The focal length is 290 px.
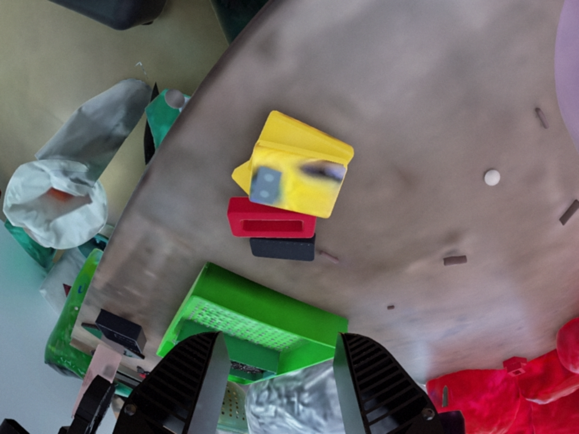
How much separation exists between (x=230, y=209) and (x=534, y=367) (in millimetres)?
517

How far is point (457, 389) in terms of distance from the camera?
1.077 ft

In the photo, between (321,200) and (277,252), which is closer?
(321,200)

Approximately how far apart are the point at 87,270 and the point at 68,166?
0.491 metres

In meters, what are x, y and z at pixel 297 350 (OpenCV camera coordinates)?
(0.009, 0.149, 0.305)

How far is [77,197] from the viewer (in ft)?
1.945

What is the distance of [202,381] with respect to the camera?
80 millimetres

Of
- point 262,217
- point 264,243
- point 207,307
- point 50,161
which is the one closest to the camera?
point 262,217

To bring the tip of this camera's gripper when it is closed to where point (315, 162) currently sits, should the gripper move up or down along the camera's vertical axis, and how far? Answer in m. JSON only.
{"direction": "up", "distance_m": 0.072}

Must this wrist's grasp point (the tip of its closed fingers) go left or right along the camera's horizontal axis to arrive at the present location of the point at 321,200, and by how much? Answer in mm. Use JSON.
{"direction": "right", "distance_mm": 18}

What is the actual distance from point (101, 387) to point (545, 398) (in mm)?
680

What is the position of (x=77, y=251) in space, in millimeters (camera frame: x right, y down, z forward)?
(-1356, 218, 1528)

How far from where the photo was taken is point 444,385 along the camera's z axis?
345 mm

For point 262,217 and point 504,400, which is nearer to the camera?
point 262,217

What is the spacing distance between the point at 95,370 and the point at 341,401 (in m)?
0.713

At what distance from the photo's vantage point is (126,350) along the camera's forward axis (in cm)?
50.7

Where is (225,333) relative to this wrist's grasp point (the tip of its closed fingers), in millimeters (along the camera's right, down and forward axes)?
(-68, 81, 197)

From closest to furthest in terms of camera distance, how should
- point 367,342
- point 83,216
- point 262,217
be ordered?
point 367,342
point 262,217
point 83,216

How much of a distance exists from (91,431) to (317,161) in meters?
0.509

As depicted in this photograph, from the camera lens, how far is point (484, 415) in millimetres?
293

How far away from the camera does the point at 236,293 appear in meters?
0.214

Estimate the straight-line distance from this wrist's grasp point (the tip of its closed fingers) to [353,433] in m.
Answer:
0.047

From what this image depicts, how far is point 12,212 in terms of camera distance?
1.749 feet

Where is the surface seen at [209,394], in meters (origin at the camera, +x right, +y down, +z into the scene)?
(-0.027, 0.059, 0.083)

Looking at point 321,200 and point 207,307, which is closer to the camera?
point 321,200

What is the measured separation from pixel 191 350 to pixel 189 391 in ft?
0.050

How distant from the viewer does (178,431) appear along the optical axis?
0.253ft
